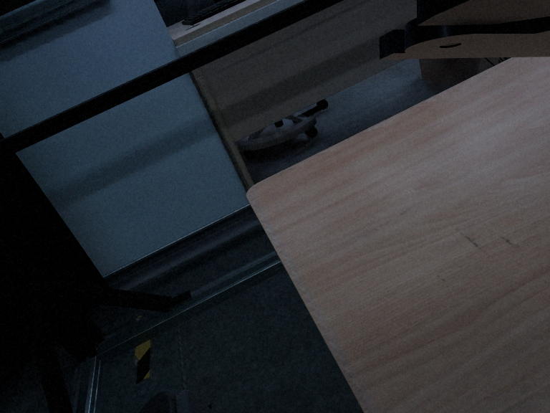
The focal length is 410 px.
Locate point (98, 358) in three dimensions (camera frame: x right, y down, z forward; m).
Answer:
(-0.558, 0.481, 1.283)

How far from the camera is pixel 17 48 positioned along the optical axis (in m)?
1.212

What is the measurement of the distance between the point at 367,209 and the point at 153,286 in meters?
1.285

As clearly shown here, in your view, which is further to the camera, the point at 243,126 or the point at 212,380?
the point at 243,126

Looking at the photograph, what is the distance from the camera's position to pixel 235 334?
3.917 feet

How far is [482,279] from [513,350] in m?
0.062

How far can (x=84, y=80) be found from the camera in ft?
4.258

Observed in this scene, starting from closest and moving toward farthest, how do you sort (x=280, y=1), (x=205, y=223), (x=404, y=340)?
(x=404, y=340)
(x=280, y=1)
(x=205, y=223)

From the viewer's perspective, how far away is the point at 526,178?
379 mm

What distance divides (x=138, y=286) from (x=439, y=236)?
142.8cm

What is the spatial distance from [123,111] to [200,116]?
0.850 ft

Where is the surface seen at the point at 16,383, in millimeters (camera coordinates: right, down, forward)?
(-879, 599, 1379)

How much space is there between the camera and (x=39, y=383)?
133.5 cm

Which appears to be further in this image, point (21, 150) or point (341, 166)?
point (21, 150)

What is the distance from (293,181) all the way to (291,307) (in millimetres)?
738

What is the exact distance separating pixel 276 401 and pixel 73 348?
2.236 ft

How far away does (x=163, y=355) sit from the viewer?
1233 mm

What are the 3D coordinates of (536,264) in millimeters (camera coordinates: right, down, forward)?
(192, 43, 299)

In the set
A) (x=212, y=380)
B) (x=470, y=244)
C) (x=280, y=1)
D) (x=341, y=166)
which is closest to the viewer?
(x=470, y=244)

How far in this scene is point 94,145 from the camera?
139.1 centimetres

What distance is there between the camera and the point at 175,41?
1.308 m

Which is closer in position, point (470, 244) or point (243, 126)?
point (470, 244)

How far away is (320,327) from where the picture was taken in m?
0.325
